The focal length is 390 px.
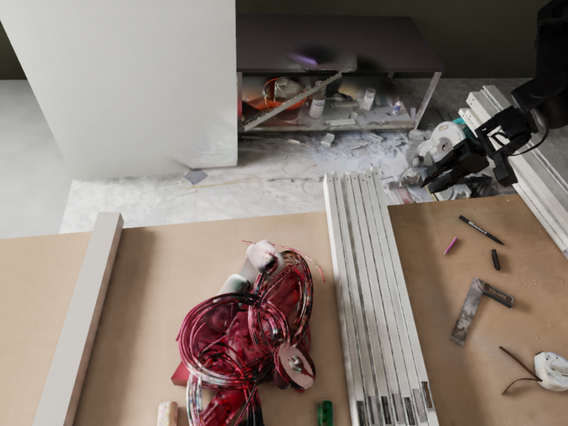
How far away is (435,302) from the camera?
95.3cm

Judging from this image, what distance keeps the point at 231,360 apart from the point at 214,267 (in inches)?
10.49

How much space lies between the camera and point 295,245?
102.0cm

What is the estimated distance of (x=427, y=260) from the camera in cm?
102.8

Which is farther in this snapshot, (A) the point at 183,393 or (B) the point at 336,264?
(B) the point at 336,264

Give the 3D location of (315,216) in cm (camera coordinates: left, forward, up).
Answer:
(-8.8, 108.6, -0.9)

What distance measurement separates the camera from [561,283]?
3.344ft

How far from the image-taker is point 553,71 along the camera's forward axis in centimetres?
84.5

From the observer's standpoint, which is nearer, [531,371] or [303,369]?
[303,369]

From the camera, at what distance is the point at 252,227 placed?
1043mm

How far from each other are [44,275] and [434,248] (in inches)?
38.93

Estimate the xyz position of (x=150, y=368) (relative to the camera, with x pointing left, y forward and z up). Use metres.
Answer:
(0.279, 0.799, -0.325)

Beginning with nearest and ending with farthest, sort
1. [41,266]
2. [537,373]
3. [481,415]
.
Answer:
[481,415], [537,373], [41,266]

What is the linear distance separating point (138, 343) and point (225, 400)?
9.20 inches

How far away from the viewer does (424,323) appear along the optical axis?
0.92 m

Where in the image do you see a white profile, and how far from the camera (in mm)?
(391, 241), 999 mm

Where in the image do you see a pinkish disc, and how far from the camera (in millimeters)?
(294, 365), 735 millimeters

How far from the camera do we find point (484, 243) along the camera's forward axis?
107.9 centimetres

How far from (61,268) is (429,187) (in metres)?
0.98
